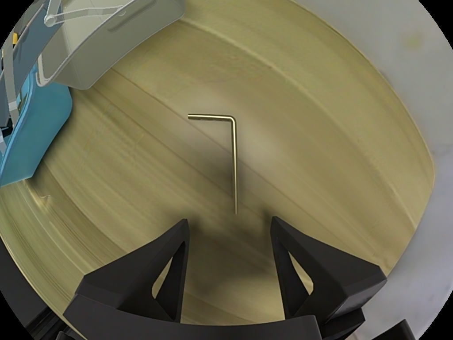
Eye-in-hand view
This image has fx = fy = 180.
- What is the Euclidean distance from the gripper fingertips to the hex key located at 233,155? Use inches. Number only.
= 2.1
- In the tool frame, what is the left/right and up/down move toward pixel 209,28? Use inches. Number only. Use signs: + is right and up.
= -0.7, 5.9
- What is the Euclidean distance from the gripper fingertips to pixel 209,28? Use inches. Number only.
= 6.9
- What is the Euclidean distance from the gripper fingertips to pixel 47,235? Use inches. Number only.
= 10.5
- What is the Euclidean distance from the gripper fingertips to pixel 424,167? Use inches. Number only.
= 12.0
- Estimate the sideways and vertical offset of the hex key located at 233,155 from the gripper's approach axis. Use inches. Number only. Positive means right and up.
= 0.2, 1.3
